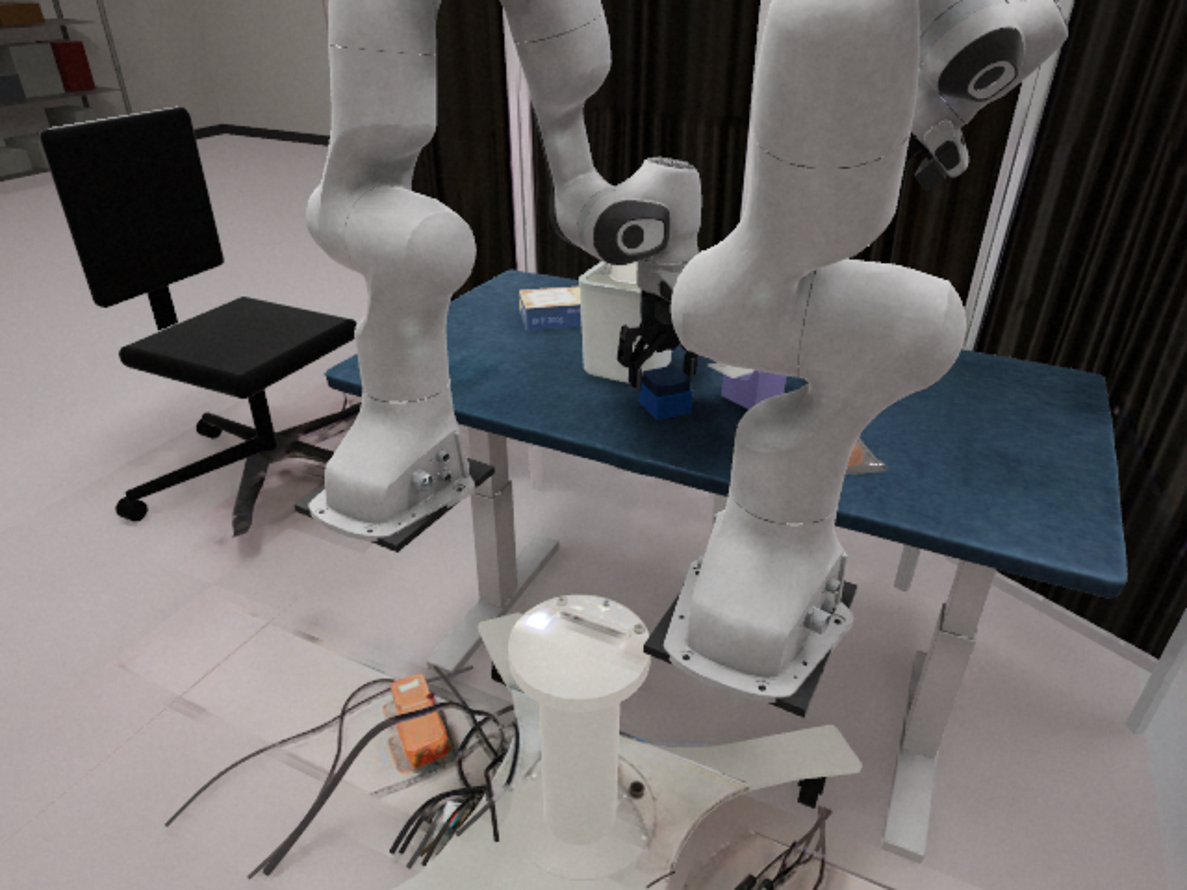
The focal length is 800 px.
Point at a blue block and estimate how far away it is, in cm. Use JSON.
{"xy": [672, 388], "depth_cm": 123.3}
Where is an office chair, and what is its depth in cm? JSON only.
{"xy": [236, 343], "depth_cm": 208.5}
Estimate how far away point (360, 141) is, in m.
0.850
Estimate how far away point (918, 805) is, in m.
1.451
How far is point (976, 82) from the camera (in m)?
0.839
